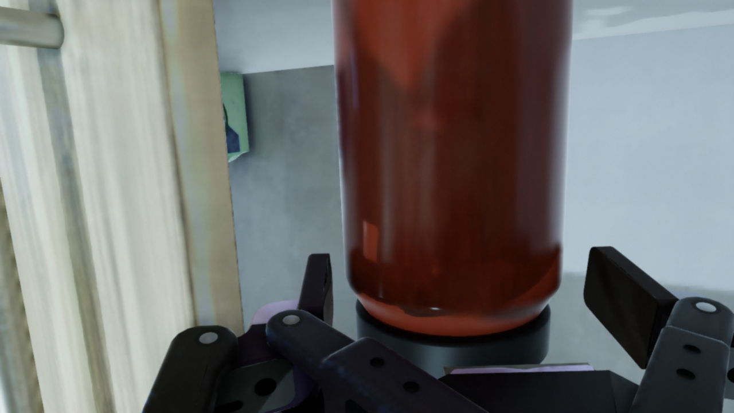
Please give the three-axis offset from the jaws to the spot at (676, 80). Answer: 17.2cm to the right; 5.0cm up; 15.6cm forward.
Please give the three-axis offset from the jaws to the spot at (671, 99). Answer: 17.1cm to the right; 3.8cm up; 15.5cm forward.
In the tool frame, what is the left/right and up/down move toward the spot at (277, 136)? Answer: 11.5cm to the left; 1.7cm down.
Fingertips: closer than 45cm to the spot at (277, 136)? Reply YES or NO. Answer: YES.
